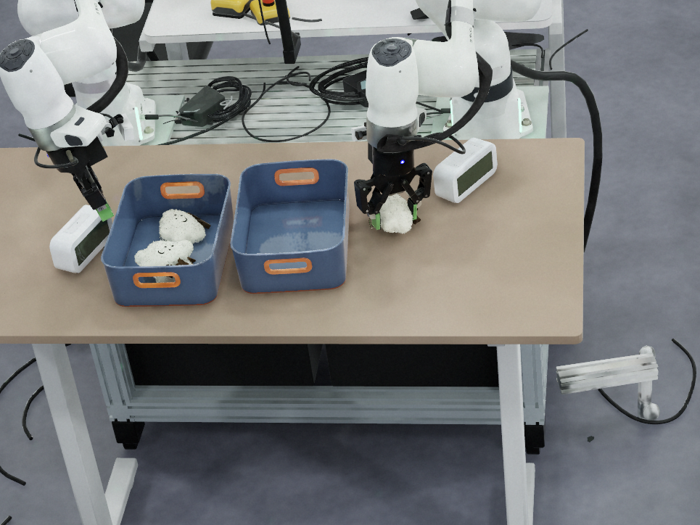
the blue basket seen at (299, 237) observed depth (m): 3.05
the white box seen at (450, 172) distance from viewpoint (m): 3.07
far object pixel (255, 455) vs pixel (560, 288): pixel (255, 455)
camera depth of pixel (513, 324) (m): 2.82
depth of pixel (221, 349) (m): 3.82
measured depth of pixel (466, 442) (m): 3.90
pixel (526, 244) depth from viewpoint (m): 2.99
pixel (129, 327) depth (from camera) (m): 2.91
